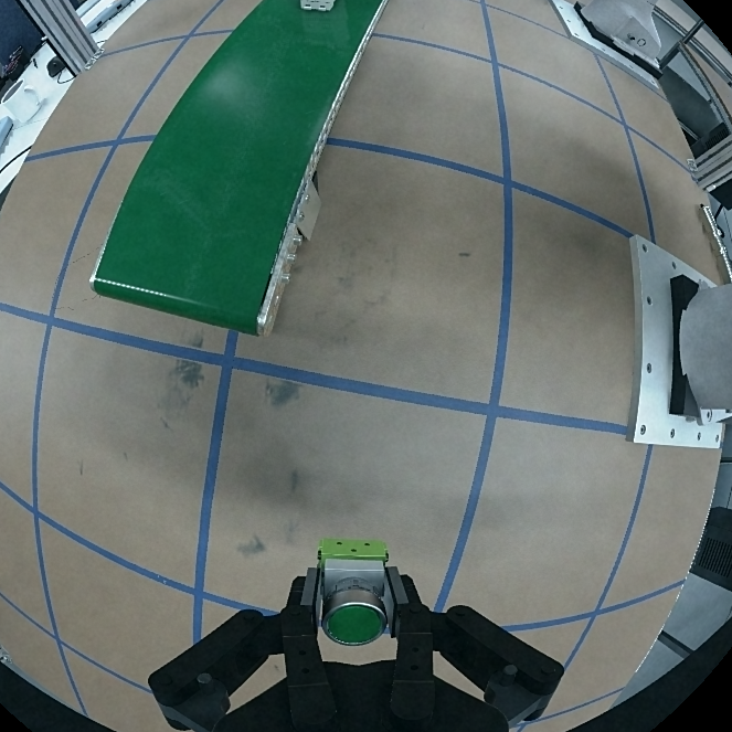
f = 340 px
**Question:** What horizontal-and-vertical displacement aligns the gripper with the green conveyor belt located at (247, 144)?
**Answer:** 8.2 cm to the left; 29.7 cm up.

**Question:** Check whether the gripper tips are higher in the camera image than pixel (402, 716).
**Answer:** Yes.

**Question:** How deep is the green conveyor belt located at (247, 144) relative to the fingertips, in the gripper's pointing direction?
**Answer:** 6.1 cm.

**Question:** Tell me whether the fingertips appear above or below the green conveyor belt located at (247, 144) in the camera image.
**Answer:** Below.

